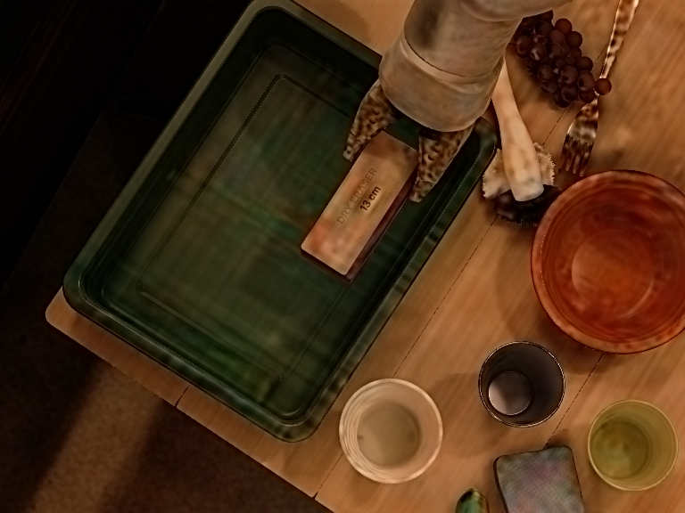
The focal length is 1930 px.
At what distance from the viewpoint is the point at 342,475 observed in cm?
177.0

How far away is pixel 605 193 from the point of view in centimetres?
176.3

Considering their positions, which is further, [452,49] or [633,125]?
[633,125]

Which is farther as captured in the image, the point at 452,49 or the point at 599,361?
the point at 599,361

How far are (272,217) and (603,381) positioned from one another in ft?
1.12

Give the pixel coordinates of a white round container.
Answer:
(409, 435)

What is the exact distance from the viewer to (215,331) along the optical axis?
1.78 meters

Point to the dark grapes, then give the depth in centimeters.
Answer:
(552, 62), 179.4 centimeters

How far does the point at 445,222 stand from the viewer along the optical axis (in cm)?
173.1

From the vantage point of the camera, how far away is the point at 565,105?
5.932ft

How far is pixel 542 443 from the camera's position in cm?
177.8

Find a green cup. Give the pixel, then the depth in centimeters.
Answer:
[636,433], 177.8 centimeters

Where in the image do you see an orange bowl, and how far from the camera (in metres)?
[609,266], 1.797 metres

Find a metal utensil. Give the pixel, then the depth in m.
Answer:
[589,114], 1.818 m

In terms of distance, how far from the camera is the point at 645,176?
1.75 metres

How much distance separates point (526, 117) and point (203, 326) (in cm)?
36.2

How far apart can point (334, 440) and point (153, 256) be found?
9.42 inches

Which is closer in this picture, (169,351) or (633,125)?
(169,351)

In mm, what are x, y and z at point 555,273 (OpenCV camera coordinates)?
(196, 16, 1781)

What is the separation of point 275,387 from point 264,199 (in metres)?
0.18

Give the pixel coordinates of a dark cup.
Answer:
(523,391)

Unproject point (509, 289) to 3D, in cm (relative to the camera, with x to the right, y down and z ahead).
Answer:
(15.5, 3.0, 179.8)

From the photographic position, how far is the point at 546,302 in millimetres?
1729
